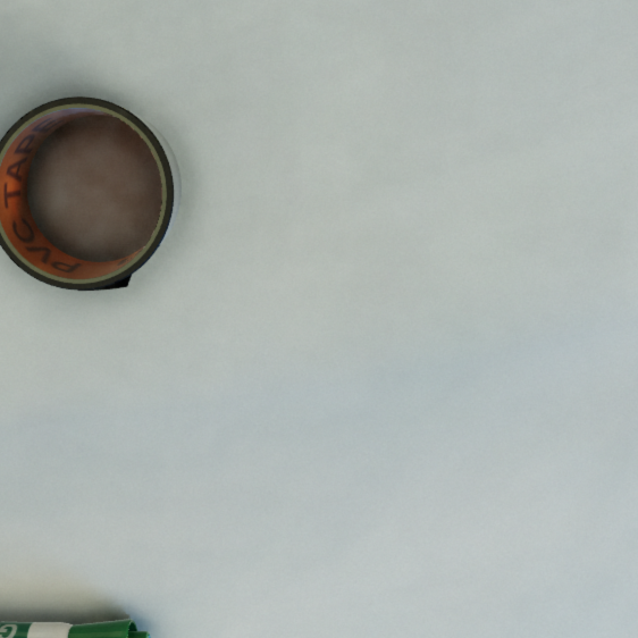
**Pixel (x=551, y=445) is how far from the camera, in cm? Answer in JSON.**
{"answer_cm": 21.2}

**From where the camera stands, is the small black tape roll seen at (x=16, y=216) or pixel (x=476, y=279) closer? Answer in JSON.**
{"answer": "small black tape roll seen at (x=16, y=216)"}

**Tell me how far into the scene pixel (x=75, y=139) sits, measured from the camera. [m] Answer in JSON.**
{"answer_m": 0.166}

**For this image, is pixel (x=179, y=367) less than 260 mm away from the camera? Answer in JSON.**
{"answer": true}

